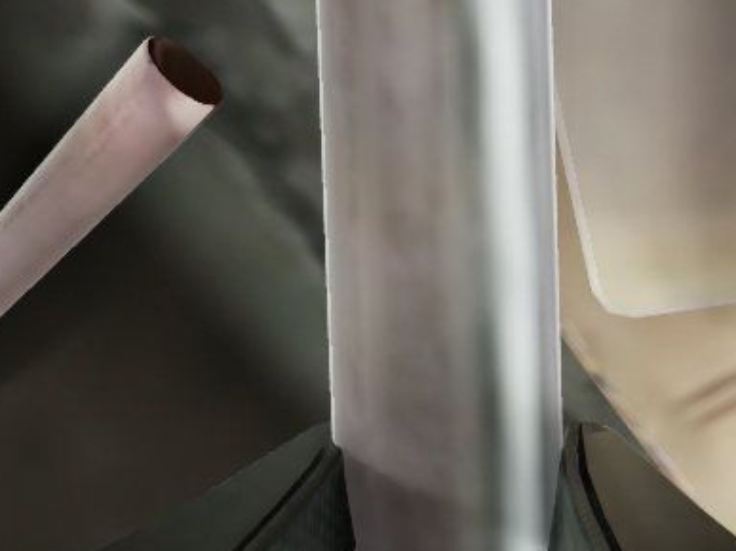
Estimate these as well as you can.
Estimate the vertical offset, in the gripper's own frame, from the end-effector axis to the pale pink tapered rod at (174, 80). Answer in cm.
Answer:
Down 1.4 cm.
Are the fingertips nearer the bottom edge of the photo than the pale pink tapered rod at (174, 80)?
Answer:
Yes.
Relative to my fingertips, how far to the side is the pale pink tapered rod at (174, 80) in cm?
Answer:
Left 7.4 cm.
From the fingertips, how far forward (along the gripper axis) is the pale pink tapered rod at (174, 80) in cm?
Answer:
18.4 cm.
